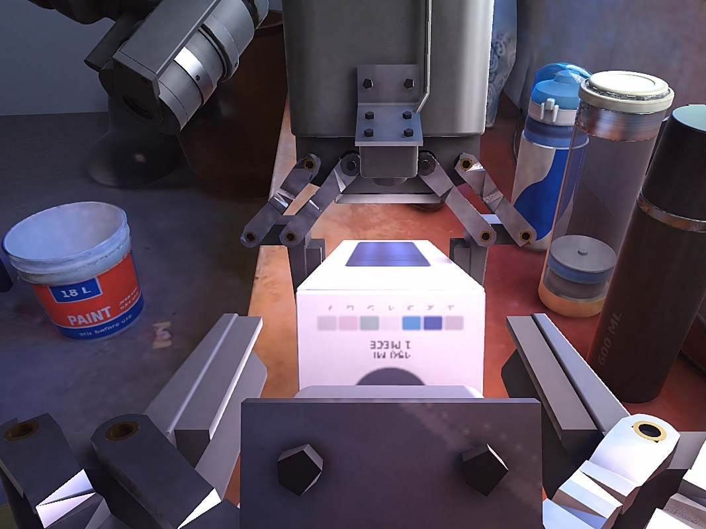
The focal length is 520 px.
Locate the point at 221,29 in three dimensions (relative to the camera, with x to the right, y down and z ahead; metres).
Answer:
(-0.097, -0.175, 0.395)

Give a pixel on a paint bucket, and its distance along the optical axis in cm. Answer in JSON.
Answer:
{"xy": [69, 274], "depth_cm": 135.6}

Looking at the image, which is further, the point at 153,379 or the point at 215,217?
the point at 215,217

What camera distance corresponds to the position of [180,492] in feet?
0.296

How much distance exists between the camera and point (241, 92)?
6.036ft

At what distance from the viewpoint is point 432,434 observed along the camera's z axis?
47 millimetres

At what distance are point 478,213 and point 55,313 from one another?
1.471 metres

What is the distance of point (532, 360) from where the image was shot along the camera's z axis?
0.136m

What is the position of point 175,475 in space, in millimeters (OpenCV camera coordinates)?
(-31, 37, 94)

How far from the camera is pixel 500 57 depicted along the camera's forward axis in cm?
90.7

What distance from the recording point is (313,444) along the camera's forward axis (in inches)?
1.86

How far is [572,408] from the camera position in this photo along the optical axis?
0.116m

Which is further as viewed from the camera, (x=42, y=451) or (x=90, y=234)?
(x=90, y=234)

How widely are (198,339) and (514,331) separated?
1435 millimetres

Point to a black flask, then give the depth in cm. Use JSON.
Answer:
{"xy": [642, 350], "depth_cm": 39.6}

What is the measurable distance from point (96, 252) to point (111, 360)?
11.72 inches

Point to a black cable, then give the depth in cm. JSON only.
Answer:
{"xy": [705, 372], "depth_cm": 45.0}

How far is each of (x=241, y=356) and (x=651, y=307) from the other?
0.341 metres

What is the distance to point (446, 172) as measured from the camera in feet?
0.828
